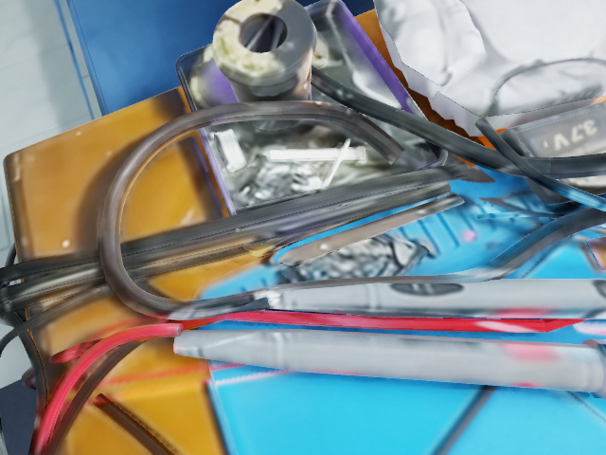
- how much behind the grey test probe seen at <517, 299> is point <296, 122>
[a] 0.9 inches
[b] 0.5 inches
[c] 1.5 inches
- c
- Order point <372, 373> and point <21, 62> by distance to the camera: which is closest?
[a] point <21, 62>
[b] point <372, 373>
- b
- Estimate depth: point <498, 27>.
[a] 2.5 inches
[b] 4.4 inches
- b
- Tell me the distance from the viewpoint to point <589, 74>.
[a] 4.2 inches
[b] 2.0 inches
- a
